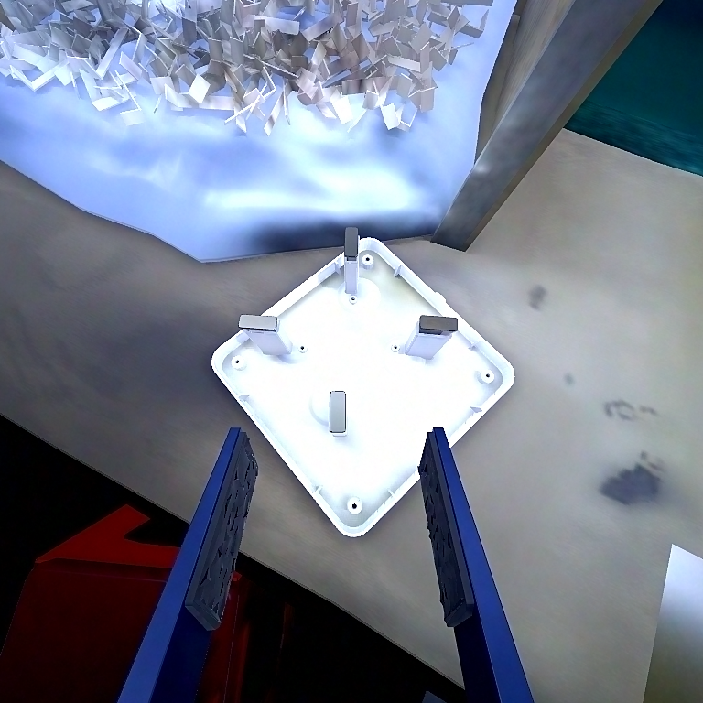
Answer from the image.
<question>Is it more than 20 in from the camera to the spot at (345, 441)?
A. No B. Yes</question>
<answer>A</answer>
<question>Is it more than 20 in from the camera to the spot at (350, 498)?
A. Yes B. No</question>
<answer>B</answer>
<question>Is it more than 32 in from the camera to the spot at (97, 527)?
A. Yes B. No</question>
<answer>B</answer>
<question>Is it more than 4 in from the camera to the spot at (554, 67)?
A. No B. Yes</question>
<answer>B</answer>
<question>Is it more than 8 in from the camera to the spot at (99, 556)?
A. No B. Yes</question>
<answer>B</answer>
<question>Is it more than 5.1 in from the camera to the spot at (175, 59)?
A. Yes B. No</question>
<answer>A</answer>
